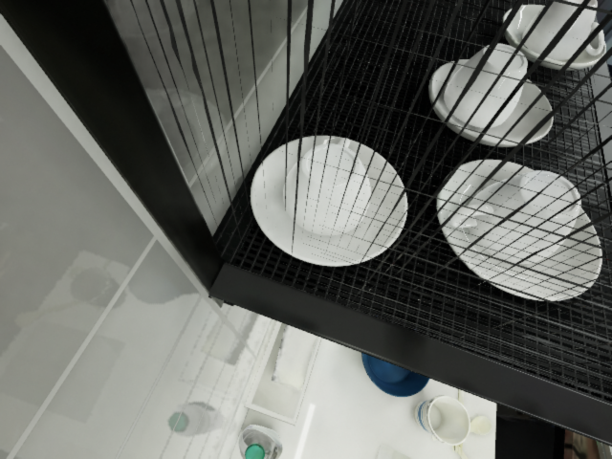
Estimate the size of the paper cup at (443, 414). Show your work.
Physical size ≈ 11.8 cm
Opposite edges: (431, 402), (466, 437)
Size in the image = √((466 - 431)² + (437 - 402)²) = 49 px
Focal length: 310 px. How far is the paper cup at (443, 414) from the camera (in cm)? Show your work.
Distance from the camera = focal length × physical size / size in the image = 310 × 11.8 / 49 = 74.7 cm
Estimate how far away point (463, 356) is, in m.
0.197
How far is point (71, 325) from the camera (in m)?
0.124
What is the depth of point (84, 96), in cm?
7.8
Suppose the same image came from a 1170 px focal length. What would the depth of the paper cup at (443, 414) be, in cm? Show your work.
Distance from the camera = focal length × physical size / size in the image = 1170 × 11.8 / 49 = 281.8 cm
